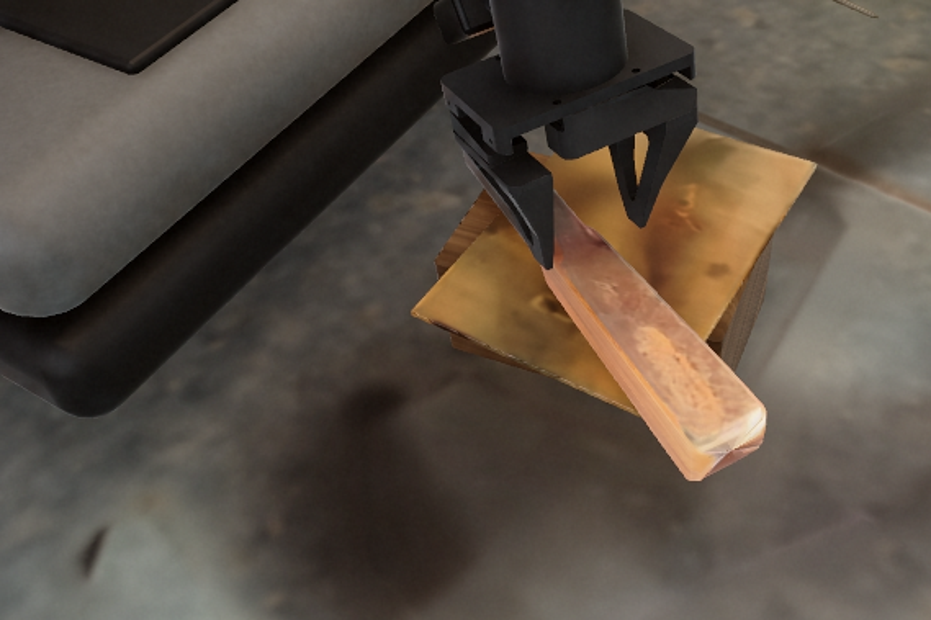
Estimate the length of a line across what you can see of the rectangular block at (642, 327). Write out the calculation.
True size ~ 4.7 cm
Endpoints: (600, 359), (671, 307)
Size in the image = sqrt((671 - 600)**2 + (359 - 307)**2) = 88 px
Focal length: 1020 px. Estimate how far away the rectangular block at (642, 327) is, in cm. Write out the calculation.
Distance from the camera = focal length * true size / size in the image = 1020 * 4.7 / 88 = 54.5 cm
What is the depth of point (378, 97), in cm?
71.4
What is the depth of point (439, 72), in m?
0.761
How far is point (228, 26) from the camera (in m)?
0.612
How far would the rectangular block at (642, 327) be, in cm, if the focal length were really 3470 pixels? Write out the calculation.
Distance from the camera = focal length * true size / size in the image = 3470 * 4.7 / 88 = 185.3 cm
